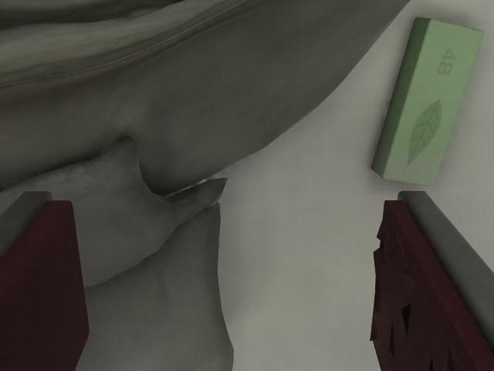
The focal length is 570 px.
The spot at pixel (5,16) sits 85 millimetres from the gripper's fingertips.
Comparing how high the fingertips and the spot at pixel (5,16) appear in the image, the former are lower.
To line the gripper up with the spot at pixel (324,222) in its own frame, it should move 32 millimetres to the right and 55 millimetres down.
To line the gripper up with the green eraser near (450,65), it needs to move 70 millimetres to the right.
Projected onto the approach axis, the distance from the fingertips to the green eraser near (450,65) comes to 121 millimetres.
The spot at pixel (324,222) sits 137 millimetres from the gripper's fingertips.
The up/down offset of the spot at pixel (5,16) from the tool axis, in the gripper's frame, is 25 millimetres up.
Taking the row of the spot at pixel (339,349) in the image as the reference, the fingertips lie above it.
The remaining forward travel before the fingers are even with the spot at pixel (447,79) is 121 millimetres.
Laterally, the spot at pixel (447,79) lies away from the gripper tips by 69 millimetres to the right.
